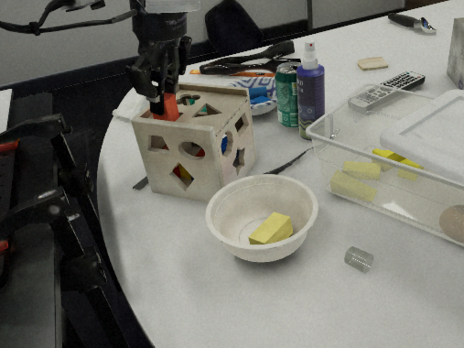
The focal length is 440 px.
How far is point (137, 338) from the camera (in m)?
1.383
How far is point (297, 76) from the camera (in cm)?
79.0
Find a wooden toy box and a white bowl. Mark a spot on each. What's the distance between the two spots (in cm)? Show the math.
Wooden toy box: pixel (214, 123), depth ≈ 67.3 cm
White bowl: pixel (226, 221), depth ≈ 65.0 cm
Gap in the image plane ≈ 14.6 cm
Depth gap = 67.3 − 65.0 = 2.3 cm
Distance = √(gap in the image plane² + depth gap²) = √(14.6² + 2.3²) = 14.8 cm
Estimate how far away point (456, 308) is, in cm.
52.2
